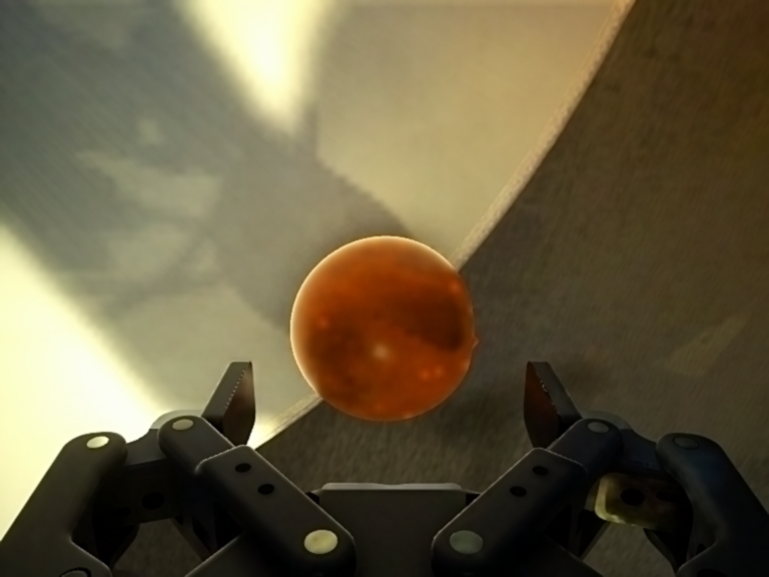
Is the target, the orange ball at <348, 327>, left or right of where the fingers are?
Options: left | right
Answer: left
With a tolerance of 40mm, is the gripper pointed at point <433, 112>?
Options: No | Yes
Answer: No
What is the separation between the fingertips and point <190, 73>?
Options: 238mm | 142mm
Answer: 142mm
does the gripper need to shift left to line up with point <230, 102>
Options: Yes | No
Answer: Yes
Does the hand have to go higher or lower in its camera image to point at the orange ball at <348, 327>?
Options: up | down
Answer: up
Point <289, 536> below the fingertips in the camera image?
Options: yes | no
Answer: yes
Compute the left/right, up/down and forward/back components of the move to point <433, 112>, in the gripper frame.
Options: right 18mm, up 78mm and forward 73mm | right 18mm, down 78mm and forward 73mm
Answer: right 18mm, up 78mm and forward 73mm
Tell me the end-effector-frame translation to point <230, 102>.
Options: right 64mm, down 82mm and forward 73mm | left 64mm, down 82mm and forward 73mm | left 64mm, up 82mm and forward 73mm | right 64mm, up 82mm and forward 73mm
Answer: left 64mm, up 82mm and forward 73mm
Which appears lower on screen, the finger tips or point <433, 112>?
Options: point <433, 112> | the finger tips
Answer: the finger tips
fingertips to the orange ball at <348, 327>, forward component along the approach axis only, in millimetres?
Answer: 6mm
